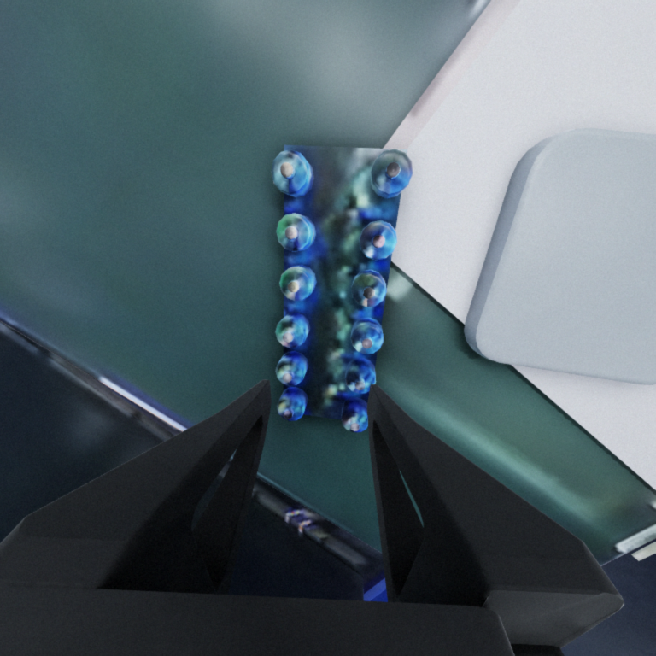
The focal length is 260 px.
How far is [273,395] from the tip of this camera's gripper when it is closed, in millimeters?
95

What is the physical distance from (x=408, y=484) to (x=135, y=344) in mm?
213

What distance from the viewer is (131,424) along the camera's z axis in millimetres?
252

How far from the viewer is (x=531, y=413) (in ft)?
0.592

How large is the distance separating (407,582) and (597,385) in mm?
182

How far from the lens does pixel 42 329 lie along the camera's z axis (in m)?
0.200

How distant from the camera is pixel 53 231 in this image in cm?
17.4

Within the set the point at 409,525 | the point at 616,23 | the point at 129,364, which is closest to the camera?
the point at 409,525

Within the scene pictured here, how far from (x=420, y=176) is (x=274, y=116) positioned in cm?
8.5

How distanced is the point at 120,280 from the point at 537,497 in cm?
34.9

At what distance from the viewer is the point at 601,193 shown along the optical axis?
120 millimetres

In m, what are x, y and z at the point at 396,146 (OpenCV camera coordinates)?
(0.035, -0.093, 0.134)

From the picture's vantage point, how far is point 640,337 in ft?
0.454

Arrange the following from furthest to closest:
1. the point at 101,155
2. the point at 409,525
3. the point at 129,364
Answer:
the point at 129,364 → the point at 101,155 → the point at 409,525

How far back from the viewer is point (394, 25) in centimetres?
12.3

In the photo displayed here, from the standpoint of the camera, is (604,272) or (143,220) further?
(143,220)

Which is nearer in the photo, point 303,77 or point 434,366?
point 303,77

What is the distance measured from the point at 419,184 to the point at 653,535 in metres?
0.321

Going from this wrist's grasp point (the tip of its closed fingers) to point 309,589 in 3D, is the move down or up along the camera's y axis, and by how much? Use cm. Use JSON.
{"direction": "down", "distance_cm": 22.6}

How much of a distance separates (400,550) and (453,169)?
0.541 feet

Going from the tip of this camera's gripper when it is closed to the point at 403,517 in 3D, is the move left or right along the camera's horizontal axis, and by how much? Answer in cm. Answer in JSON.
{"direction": "right", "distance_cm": 2.8}

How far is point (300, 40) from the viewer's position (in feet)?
0.423

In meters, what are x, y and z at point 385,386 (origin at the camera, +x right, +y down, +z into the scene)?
(0.041, 0.042, 0.185)

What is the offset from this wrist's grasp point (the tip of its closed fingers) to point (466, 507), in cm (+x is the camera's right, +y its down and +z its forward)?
(2.8, 0.3, -6.9)

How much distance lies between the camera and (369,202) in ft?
0.451

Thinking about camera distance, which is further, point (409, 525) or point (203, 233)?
point (203, 233)

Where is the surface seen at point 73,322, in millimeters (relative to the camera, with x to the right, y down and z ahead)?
(-191, -4, 195)
